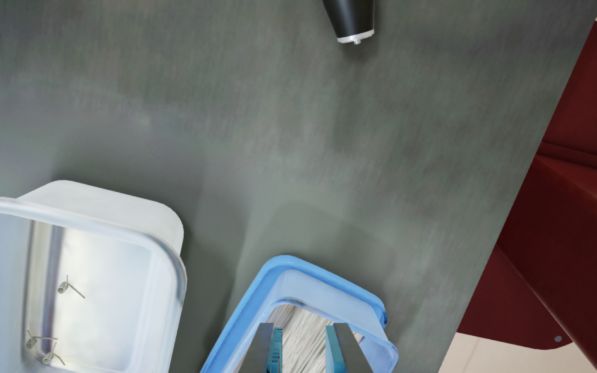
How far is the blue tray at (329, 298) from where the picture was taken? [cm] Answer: about 25.0 cm
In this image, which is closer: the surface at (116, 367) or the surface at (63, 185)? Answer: the surface at (63, 185)
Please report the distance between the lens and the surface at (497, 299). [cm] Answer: about 79.0 cm
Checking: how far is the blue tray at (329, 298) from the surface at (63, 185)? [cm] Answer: about 14.5 cm
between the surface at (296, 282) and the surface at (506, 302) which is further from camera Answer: the surface at (506, 302)
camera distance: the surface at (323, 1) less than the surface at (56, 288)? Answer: yes
